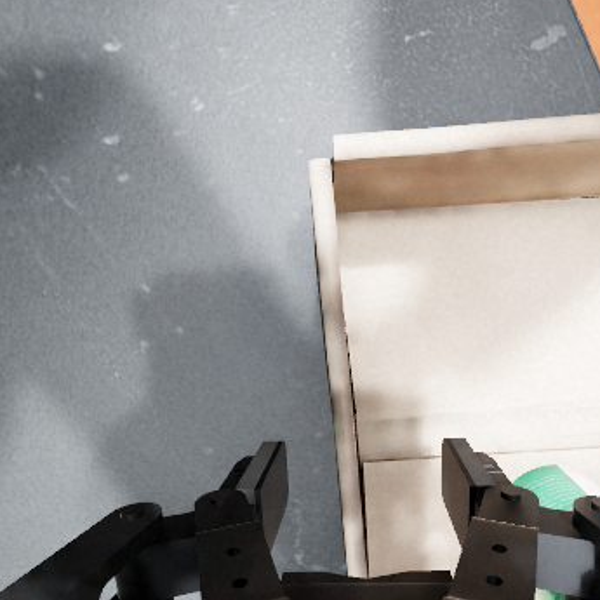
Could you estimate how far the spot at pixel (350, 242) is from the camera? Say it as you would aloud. Two hundred five millimetres
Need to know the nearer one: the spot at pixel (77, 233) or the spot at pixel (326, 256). The spot at pixel (326, 256)
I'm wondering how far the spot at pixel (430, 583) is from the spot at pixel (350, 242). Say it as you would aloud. One hundred fifty-one millimetres
